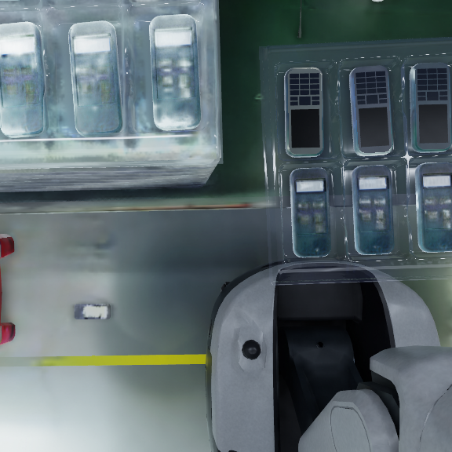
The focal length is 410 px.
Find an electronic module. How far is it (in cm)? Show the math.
Location: (89, 44)
Edge pixels: (71, 79), (119, 75)
Apparent size = √((119 - 71)² + (79 - 75)²) = 48 px
True size ≈ 5.3 cm
Distance = focal length · true size / apparent size = 410 · 5.3 / 48 = 45.3 cm
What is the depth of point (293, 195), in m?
0.58
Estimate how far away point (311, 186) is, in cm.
58.6
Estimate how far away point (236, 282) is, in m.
1.17
